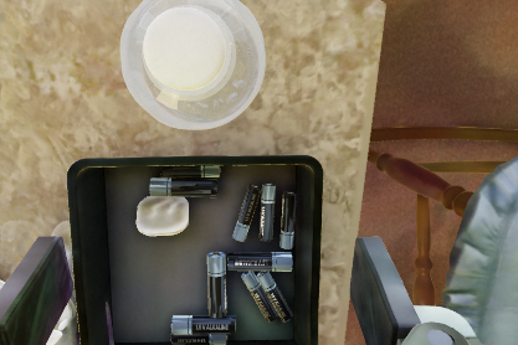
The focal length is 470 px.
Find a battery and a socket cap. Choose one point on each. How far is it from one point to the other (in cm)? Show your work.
Battery: pixel (263, 261), depth ≈ 35.5 cm
Socket cap: pixel (173, 209), depth ≈ 34.7 cm
Gap across the image ≈ 7.8 cm
Depth gap = 35.5 - 34.7 = 0.8 cm
Distance = √(gap across the image² + depth gap²) = √(7.8² + 0.8²) = 7.8 cm
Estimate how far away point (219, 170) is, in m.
0.348
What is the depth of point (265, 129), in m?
0.359
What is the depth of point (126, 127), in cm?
35.5
